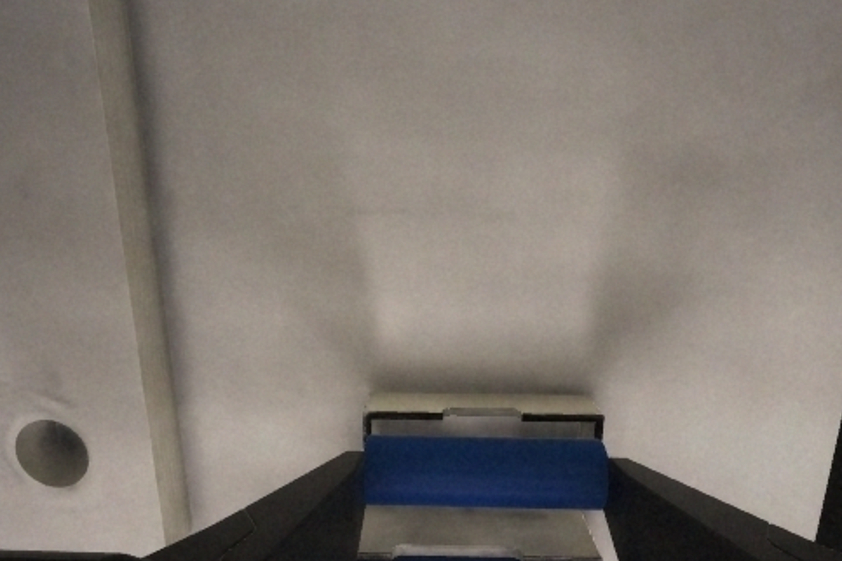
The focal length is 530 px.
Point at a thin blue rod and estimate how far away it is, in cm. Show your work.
Pixel: (452, 481)
Opposite edges: (364, 470), (608, 474)
Apparent size = sqrt((608 - 364)^2 + (474 - 470)^2) = 244 px
True size: about 4.8 cm
Depth = focal length * true size / apparent size = 530 * 4.8 / 244 = 10.4 cm
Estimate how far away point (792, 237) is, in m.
0.120
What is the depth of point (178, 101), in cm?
11.6
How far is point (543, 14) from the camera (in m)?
0.110
